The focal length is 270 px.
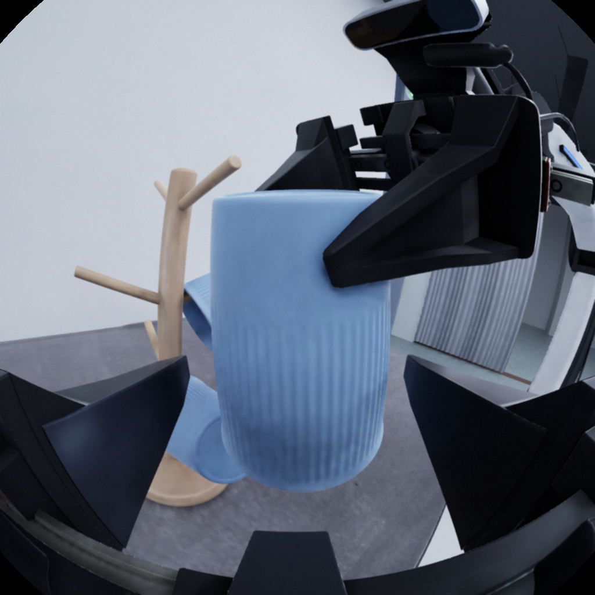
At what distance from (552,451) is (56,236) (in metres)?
0.733

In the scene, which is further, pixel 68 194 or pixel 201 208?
pixel 201 208

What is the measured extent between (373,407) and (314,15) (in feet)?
4.556

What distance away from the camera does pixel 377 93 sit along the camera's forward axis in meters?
1.182

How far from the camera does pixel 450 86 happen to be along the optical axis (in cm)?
9.6

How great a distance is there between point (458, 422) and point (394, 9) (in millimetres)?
167

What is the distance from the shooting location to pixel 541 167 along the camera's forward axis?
54 millimetres

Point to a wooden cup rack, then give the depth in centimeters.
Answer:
(171, 278), 21.5 centimeters

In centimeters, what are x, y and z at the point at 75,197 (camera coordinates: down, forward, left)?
(-22.6, 43.6, 50.3)

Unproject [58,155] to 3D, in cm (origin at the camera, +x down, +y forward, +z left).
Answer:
(-31.4, 36.7, 52.8)

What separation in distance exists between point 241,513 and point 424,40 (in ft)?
1.394

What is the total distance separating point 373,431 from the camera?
0.317ft

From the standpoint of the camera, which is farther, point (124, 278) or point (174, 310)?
point (124, 278)

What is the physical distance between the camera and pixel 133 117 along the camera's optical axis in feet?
1.537

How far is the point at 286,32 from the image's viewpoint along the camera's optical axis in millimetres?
658

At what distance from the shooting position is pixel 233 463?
0.516ft

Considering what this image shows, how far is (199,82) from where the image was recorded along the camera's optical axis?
54.7 cm

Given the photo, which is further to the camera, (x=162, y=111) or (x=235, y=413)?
(x=162, y=111)
